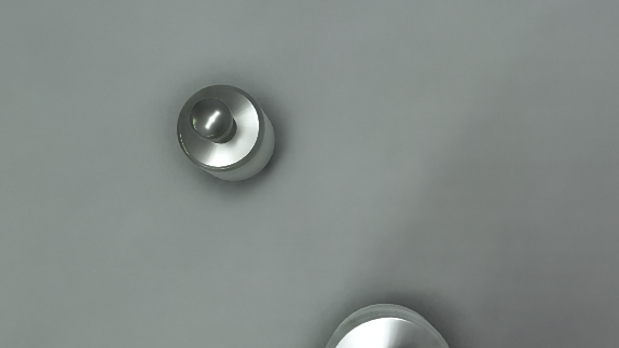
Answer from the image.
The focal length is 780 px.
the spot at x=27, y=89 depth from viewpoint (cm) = 13.7
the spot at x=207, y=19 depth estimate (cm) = 13.6
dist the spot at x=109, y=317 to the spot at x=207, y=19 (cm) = 5.3
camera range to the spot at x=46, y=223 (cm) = 13.4
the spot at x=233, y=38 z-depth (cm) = 13.5
